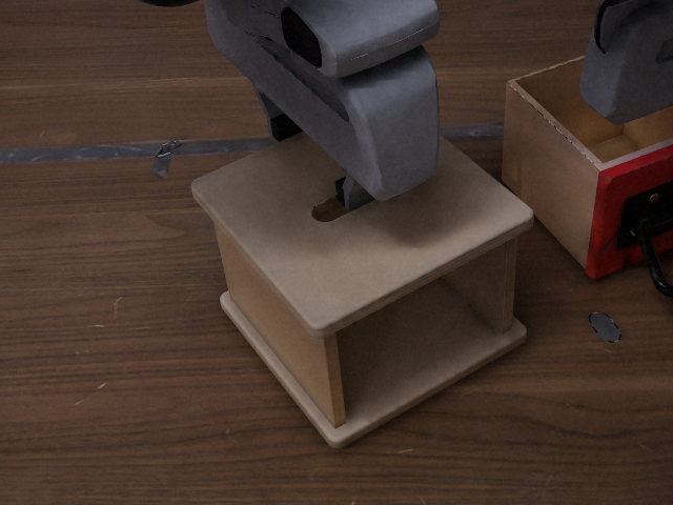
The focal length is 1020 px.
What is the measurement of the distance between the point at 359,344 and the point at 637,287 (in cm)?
19.3

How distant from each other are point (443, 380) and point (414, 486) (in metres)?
0.072

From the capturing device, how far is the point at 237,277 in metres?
0.652

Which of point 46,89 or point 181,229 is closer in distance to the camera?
point 181,229

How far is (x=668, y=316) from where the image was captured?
66.5cm

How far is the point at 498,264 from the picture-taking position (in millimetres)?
614

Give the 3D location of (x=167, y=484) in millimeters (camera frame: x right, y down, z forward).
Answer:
(-99, 136, 602)

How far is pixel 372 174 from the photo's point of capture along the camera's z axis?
517mm

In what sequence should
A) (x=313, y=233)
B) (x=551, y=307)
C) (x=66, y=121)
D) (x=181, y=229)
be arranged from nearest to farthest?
(x=313, y=233) → (x=551, y=307) → (x=181, y=229) → (x=66, y=121)

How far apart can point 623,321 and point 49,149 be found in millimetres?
477

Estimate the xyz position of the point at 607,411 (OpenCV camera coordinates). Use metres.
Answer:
(0.163, 0.096, 0.615)

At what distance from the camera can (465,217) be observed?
583 millimetres

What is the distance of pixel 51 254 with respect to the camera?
0.753m

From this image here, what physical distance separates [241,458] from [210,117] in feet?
1.138

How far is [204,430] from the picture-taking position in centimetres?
62.7

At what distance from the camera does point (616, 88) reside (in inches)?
24.08

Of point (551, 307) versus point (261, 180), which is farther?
point (551, 307)
